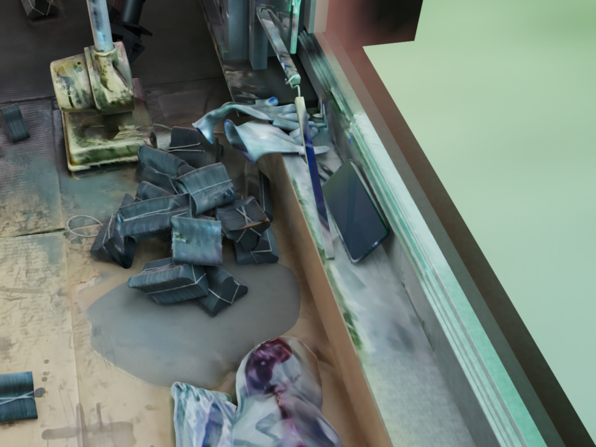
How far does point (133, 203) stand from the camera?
118.6 centimetres

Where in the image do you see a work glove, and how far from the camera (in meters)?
(254, 138), 1.134 meters

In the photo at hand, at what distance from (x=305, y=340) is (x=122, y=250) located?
13.64 inches

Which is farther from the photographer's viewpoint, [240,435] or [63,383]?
[63,383]

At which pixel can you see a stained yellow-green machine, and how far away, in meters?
(90, 101), 1.236 meters

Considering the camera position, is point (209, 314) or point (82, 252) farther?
point (82, 252)

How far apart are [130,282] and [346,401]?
384mm

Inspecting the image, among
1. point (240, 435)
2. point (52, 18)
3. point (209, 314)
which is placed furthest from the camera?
point (52, 18)

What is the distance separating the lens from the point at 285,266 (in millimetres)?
1188

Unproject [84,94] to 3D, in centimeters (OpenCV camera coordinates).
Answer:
(-38.7, -23.3, 122.4)

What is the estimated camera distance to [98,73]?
1.208 m

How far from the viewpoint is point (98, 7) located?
1.105 metres

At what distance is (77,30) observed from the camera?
163.5cm

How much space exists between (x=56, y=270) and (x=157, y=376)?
0.280 metres

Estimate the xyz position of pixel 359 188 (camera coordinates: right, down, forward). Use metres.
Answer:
(0.093, -0.053, 1.024)

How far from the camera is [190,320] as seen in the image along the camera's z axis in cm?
110.1

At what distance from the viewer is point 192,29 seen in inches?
65.79

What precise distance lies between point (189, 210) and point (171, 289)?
132 millimetres

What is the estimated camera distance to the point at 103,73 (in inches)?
46.91

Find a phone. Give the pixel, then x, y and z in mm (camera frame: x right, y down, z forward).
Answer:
(369, 223), at (105, 0, 988)
